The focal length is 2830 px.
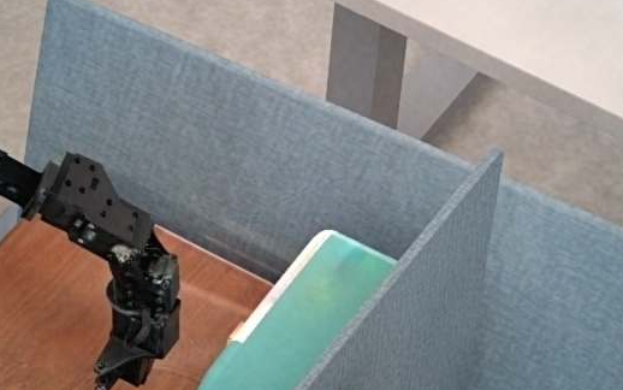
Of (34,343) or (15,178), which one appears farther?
(34,343)

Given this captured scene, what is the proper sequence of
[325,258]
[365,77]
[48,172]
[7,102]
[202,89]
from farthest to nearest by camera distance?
[7,102], [365,77], [202,89], [325,258], [48,172]

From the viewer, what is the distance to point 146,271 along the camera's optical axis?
2136 mm

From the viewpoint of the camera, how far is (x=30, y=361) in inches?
91.70

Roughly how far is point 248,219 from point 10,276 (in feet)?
0.69

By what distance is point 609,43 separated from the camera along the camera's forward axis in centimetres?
253.7

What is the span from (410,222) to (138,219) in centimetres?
32.2

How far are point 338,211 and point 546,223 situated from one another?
7.45 inches

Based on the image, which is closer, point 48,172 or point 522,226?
point 48,172

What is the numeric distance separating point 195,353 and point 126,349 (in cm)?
16.8

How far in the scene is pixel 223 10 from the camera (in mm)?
3571

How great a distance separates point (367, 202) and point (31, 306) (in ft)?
0.96

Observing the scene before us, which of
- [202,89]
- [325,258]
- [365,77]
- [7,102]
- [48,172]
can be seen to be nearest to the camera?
[48,172]

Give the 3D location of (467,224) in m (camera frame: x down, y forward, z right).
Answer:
(0.022, 2.135, 0.117)

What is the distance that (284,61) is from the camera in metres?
3.52

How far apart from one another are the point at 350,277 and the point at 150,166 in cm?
31.5

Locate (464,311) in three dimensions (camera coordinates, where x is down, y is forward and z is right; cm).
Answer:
(9.2, 223.7, 12.1)

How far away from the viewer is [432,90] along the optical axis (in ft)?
11.31

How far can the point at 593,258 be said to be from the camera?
2294mm

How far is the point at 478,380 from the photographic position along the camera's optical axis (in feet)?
7.85

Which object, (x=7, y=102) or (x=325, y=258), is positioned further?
(x=7, y=102)

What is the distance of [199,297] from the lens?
7.828ft

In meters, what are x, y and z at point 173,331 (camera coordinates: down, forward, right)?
(0.105, 2.181, -0.106)
